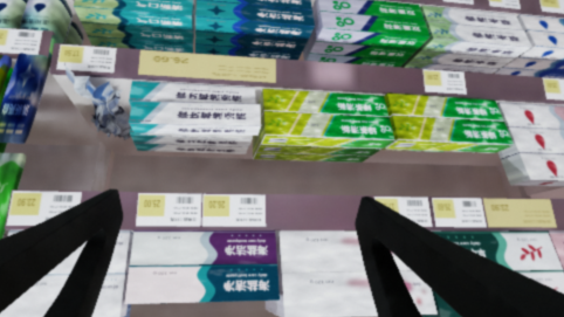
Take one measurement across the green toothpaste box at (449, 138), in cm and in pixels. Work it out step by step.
Real size ≈ 5.9 cm
Edges: (449, 150), (450, 118)
Size in pixels = √((450 - 449)² + (150 - 118)²) = 32 px
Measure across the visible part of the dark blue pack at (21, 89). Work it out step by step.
Real size ≈ 5.0 cm
Edges: (8, 85), (40, 96)
Size in pixels = √((40 - 8)² + (96 - 85)²) = 34 px
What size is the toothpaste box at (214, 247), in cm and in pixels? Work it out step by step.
Real size ≈ 19.3 cm
Edges: (131, 247), (276, 247)
Size in pixels = 276 - 131 = 145 px
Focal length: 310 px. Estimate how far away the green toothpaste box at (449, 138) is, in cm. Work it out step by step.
Distance from the camera = focal length · real size / size in pixels = 310 · 5.9 / 32 = 57.2 cm
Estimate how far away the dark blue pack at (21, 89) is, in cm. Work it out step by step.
Distance from the camera = focal length · real size / size in pixels = 310 · 5.0 / 34 = 45.6 cm
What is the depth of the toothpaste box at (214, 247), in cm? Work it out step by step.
Distance from the camera = focal length · real size / size in pixels = 310 · 19.3 / 145 = 41.3 cm
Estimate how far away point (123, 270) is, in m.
0.389
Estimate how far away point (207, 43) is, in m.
0.648
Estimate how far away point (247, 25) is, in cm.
60.0
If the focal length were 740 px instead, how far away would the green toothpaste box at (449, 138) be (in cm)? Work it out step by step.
Distance from the camera = focal length · real size / size in pixels = 740 · 5.9 / 32 = 136.4 cm
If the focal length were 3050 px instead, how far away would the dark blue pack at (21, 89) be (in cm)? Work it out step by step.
Distance from the camera = focal length · real size / size in pixels = 3050 · 5.0 / 34 = 448.5 cm
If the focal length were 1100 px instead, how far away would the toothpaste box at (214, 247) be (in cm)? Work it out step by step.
Distance from the camera = focal length · real size / size in pixels = 1100 · 19.3 / 145 = 146.4 cm
